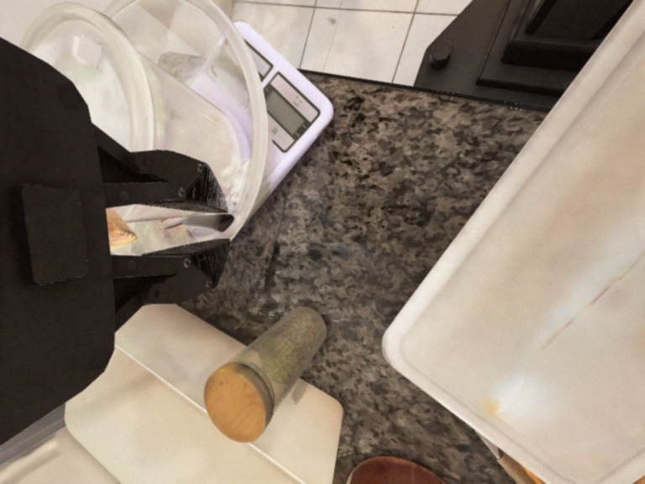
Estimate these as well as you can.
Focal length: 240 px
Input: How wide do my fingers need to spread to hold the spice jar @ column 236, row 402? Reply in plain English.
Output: Approximately 2.0 in.
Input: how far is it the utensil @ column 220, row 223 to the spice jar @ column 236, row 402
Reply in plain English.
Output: Around 4.9 in.
